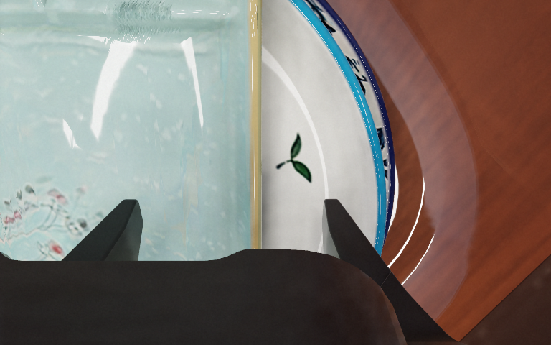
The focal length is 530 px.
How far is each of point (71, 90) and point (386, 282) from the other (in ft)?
0.404

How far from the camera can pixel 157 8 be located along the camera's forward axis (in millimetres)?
155

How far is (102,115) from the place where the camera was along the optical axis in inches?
7.13

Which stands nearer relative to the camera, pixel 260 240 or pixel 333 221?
pixel 333 221

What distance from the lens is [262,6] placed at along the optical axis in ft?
0.565

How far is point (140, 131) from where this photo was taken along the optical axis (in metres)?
0.182

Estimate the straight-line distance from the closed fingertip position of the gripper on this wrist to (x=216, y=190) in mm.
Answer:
31

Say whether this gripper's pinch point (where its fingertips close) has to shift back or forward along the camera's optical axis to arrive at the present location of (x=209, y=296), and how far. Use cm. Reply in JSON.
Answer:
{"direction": "back", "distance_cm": 11.9}

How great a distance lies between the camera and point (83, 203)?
0.197 m

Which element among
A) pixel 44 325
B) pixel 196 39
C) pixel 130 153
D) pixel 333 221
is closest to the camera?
pixel 44 325

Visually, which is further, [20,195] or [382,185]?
[20,195]

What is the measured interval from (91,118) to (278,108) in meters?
0.065

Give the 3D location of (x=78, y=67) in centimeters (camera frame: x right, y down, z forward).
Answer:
(-6.5, -3.5, 17.5)

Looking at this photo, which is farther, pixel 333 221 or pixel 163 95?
pixel 163 95

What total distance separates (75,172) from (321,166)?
3.52 inches

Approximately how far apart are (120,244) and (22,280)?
10.0cm

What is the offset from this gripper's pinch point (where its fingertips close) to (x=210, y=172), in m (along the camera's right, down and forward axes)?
(-0.010, -0.012, 0.028)

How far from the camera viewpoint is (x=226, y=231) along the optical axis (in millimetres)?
190

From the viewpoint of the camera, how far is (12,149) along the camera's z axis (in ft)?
0.630

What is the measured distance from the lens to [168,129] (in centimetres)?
18.0

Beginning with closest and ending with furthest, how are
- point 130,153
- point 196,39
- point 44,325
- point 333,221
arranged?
point 44,325, point 333,221, point 196,39, point 130,153

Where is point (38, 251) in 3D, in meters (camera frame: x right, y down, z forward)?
(-0.094, 0.031, 0.210)

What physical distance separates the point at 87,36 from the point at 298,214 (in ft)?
0.315

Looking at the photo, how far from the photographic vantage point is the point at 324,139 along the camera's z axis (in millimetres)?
187

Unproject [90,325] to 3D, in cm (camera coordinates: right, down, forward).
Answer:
(-1.2, 1.0, 3.4)

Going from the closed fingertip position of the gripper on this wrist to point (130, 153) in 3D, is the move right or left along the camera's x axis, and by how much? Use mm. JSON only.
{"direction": "left", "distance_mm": 38}
